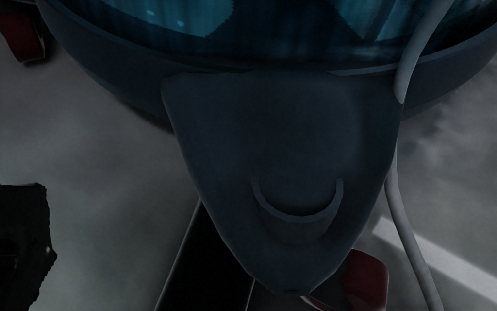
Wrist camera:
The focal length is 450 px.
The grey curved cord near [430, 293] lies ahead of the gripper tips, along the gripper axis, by 9.1 centimetres.
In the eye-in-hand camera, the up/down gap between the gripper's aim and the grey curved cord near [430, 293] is 7.6 centimetres down.
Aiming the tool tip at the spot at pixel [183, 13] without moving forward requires 3.2 centimetres left and 4.1 centimetres up.
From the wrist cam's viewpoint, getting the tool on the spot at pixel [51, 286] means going down.
